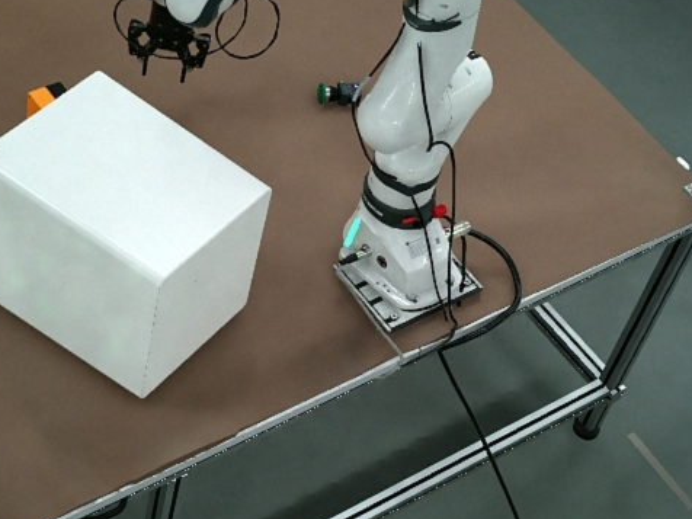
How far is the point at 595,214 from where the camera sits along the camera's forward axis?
9.811ft

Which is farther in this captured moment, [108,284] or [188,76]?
[188,76]

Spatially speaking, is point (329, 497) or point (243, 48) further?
point (329, 497)

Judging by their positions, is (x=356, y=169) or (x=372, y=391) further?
(x=372, y=391)

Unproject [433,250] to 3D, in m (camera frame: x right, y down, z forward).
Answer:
(0.146, -0.014, 2.698)

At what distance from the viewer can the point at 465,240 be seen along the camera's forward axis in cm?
288.3

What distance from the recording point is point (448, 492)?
11.322 feet

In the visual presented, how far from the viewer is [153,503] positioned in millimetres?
2588

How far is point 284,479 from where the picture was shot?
3393 mm

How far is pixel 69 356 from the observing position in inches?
100.38

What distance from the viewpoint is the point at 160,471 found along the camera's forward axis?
2.44m

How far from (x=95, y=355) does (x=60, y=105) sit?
386 millimetres

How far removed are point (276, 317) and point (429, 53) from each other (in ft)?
1.76

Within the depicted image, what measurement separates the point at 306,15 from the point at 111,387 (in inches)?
39.52

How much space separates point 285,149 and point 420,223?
388 mm

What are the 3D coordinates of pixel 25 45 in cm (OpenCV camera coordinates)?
(-58.9, -39.3, 299.3)

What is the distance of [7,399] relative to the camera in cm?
247.7
